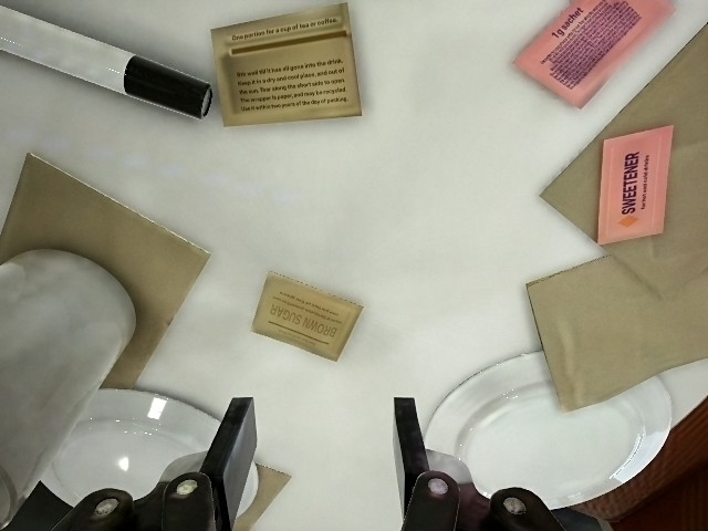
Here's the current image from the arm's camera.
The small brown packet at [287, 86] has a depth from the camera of 21.3 centimetres.
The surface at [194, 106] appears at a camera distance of 20.5 centimetres.
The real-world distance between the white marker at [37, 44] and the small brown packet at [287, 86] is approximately 10.9 centimetres.
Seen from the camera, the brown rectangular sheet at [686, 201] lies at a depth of 24.3 centimetres.
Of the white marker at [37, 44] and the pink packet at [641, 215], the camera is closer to the white marker.
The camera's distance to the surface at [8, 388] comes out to 18.3 centimetres.
